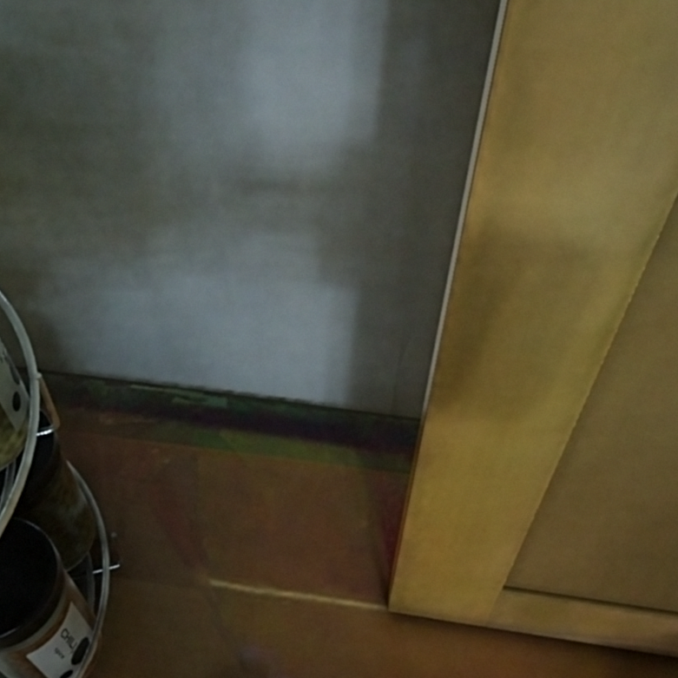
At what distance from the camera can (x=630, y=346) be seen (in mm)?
240

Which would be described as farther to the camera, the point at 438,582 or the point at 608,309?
the point at 438,582

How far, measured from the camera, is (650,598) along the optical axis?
13.96 inches

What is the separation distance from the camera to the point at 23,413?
0.274 metres

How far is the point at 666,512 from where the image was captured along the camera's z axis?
0.993ft

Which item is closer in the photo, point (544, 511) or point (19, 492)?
point (19, 492)

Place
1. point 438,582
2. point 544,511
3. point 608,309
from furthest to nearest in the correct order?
point 438,582 > point 544,511 > point 608,309

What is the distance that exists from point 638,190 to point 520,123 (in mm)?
32

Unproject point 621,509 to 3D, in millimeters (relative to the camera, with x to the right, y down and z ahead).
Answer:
(97, 59, 305)

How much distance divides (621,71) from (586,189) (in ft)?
0.099

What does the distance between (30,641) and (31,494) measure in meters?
0.053

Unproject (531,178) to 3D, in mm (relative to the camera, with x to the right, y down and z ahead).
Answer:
(43, -36, 197)

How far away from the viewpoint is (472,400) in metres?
0.263

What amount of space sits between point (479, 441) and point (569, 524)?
0.210ft

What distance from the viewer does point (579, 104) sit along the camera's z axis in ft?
0.593

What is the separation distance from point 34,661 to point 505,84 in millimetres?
262

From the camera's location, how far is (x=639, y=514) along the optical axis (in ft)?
1.004

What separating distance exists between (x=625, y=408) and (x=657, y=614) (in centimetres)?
14.2

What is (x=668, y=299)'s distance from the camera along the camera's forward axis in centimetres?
22.4

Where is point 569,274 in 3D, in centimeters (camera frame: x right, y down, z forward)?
(5.7, -1.6, 21.8)

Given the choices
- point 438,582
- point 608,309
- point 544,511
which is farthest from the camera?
point 438,582

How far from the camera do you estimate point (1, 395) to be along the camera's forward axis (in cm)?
25.5
